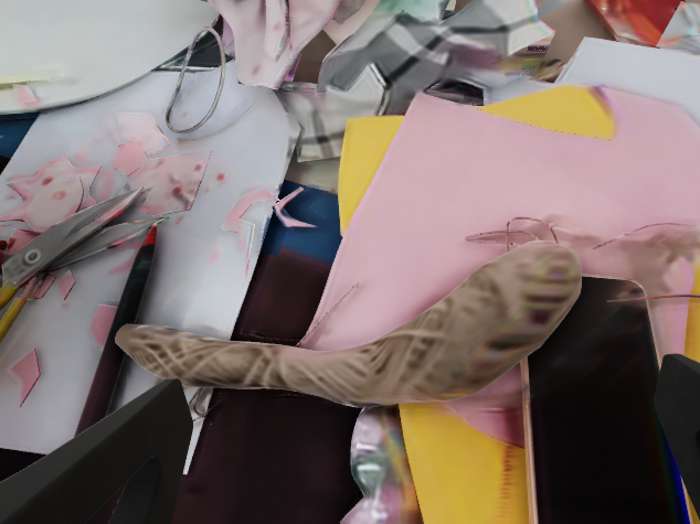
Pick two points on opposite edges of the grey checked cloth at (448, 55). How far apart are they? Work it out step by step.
Physical span ≈ 20.0 cm
Endpoints: (295, 118), (538, 19)
Span in the image = √((538 − 295)² + (118 − 19)²) = 262 px
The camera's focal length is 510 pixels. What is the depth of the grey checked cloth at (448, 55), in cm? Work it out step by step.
Distance from the camera = focal length × physical span ÷ span in the image = 510 × 20.0 ÷ 262 = 38.9 cm
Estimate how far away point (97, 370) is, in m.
0.278
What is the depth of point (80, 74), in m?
0.423
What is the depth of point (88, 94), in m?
0.413
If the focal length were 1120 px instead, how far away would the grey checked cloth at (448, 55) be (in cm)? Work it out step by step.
Distance from the camera = focal length × physical span ÷ span in the image = 1120 × 20.0 ÷ 262 = 85.5 cm
